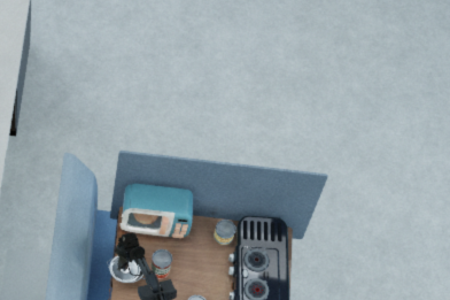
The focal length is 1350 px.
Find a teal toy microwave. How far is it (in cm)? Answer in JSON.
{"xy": [149, 214], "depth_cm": 433.2}
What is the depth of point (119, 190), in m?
4.42
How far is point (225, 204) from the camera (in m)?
4.48
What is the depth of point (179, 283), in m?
4.40
